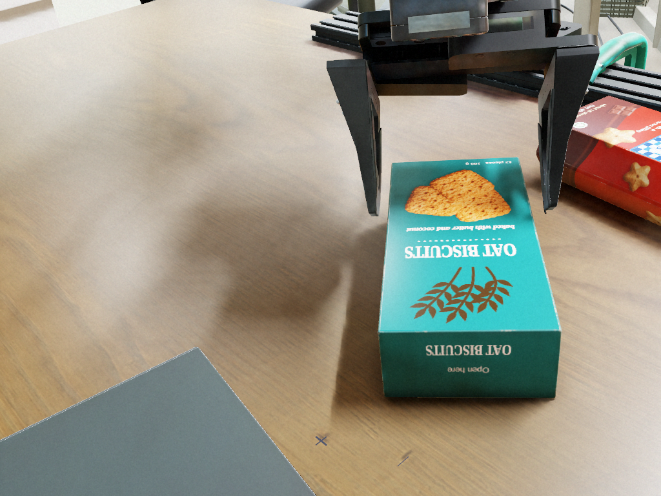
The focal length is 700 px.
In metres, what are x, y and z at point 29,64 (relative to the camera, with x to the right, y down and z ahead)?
(-0.359, -0.218, 0.838)

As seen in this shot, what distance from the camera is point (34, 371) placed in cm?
37.0

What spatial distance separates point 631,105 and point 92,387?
0.38 meters

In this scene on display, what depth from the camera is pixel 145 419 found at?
0.22 metres

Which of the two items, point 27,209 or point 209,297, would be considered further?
point 27,209

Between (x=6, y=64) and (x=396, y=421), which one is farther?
(x=6, y=64)

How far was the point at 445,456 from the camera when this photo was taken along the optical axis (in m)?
0.30

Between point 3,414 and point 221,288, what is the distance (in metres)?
0.13

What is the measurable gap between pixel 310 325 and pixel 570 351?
0.435 ft

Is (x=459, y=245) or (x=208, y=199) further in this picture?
(x=208, y=199)

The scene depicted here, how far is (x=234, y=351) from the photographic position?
367 millimetres

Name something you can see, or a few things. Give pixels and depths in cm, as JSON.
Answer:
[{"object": "teal cookie box", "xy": [488, 304], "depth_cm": 31.3}]

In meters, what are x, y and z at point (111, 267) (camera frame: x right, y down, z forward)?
(-0.139, 0.012, 0.447)

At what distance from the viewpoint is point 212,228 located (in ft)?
1.56

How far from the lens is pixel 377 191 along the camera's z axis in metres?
0.38

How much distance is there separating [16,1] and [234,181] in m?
0.91

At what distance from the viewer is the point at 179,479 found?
7.76 inches

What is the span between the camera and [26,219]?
1.684 ft
